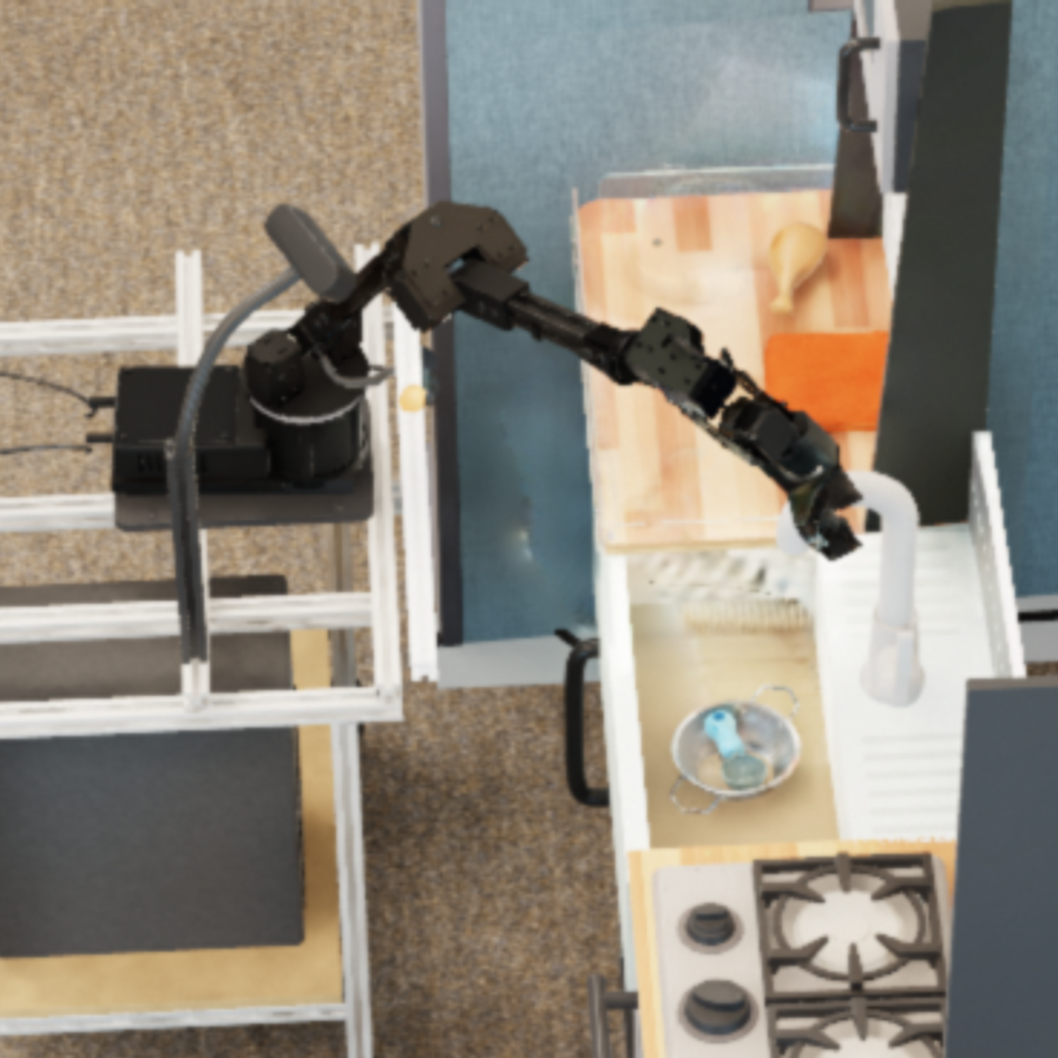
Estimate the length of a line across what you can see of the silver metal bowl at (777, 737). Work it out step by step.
Real size: about 9.5 cm
Opposite edges: (679, 768), (796, 729)
Apparent size = sqrt((796 - 679)^2 + (768 - 729)^2) = 123 px
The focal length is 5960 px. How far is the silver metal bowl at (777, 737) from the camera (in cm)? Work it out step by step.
Distance = focal length * real size / apparent size = 5960 * 9.5 / 123 = 460.3 cm
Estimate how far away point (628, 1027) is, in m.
4.93
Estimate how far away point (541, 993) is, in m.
5.00
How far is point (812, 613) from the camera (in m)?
4.67
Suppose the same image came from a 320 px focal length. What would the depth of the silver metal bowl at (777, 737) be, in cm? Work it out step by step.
Distance = focal length * real size / apparent size = 320 * 9.5 / 123 = 24.7 cm
